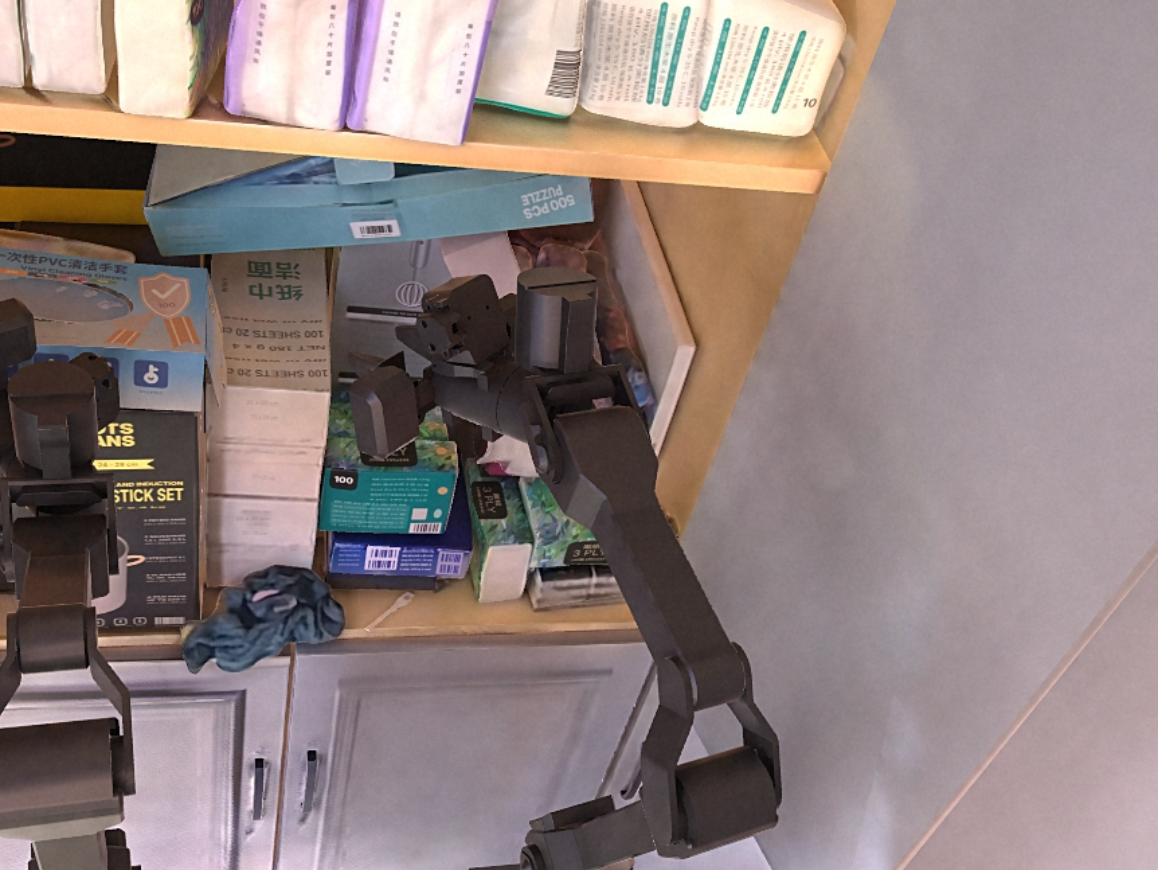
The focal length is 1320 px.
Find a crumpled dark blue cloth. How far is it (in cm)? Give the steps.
Location: (249, 615)
Edges: (182, 645), (331, 591)
Span in the image = sqrt((331 - 182)^2 + (645 - 591)^2) = 158 px
Actual span ≈ 16.3 cm
Depth = focal length * actual span / span in the image = 1320 * 16.3 / 158 = 136.2 cm
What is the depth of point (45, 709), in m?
1.397
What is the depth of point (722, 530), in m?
1.336
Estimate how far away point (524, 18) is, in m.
0.982
